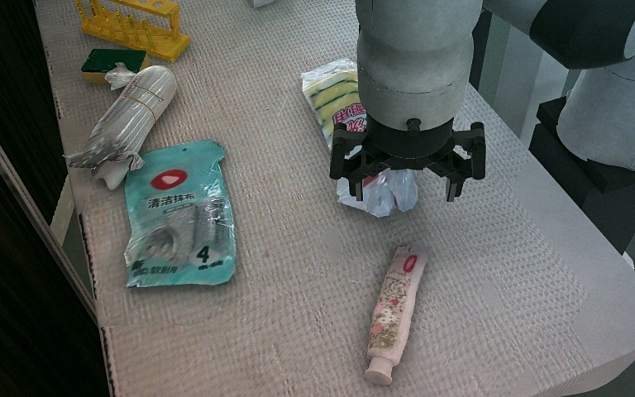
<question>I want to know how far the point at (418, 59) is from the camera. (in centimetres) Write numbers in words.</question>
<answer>forty-four centimetres</answer>
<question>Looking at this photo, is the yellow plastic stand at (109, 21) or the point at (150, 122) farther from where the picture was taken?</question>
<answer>the yellow plastic stand at (109, 21)</answer>
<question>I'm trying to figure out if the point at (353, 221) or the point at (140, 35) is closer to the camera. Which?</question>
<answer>the point at (353, 221)</answer>
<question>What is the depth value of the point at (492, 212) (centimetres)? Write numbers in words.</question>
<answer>eighty-eight centimetres</answer>
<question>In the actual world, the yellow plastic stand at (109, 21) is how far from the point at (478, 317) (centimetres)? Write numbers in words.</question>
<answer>eighty centimetres</answer>
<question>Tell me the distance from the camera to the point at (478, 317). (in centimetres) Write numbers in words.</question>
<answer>seventy-eight centimetres</answer>
